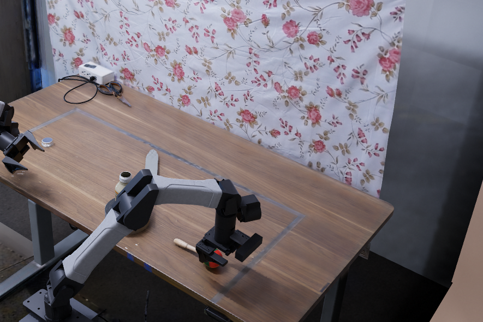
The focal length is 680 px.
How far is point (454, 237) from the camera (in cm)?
312.8
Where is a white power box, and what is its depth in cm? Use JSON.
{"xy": [105, 75], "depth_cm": 283.7}
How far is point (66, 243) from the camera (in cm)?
321.5
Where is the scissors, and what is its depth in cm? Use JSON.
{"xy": [116, 93], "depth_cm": 279.1}
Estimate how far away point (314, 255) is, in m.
2.08
